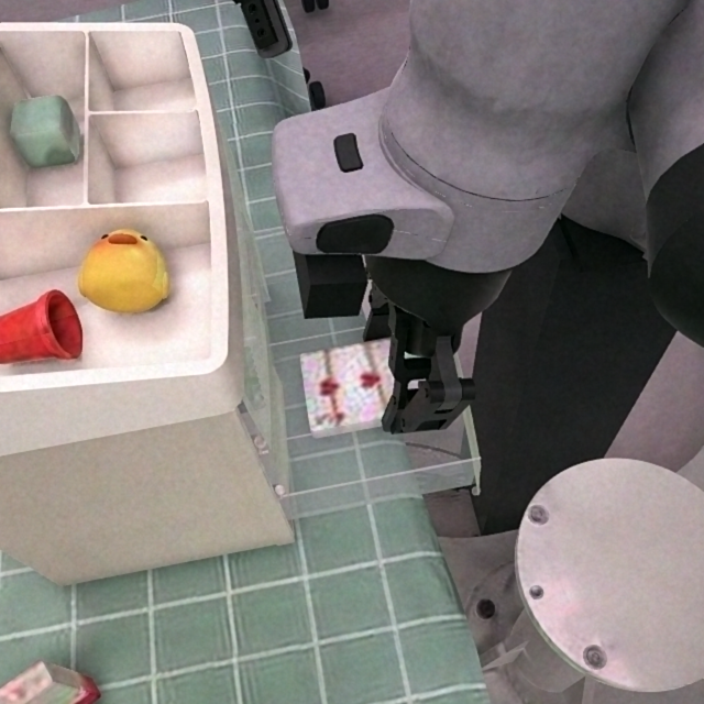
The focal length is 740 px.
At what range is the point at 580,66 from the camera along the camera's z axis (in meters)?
0.240

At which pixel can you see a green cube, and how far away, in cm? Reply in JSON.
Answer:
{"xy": [48, 120], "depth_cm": 35.8}

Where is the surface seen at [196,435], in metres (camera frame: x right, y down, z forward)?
(-0.067, 0.036, 0.321)

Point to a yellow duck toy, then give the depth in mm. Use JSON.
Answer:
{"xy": [124, 274], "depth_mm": 304}

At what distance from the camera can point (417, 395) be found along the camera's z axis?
392 mm

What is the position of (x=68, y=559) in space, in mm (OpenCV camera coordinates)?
(-161, 118, 424)

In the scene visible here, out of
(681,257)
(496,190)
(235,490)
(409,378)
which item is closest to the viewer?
(681,257)

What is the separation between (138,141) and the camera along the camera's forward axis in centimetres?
36.3

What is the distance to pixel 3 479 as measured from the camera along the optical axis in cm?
32.4

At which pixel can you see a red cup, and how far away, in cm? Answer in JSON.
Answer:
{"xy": [43, 333], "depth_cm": 29.7}

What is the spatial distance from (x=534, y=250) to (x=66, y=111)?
23.7cm

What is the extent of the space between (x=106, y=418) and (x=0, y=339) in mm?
57

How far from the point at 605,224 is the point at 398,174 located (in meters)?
0.309

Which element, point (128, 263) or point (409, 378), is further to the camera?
point (409, 378)

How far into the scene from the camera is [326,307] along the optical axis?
1.073 ft

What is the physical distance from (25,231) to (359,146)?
0.147 m

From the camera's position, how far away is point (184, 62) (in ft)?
1.306

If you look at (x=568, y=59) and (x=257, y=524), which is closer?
(x=568, y=59)

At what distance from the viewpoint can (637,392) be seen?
2.644ft

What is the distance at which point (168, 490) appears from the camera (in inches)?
14.41
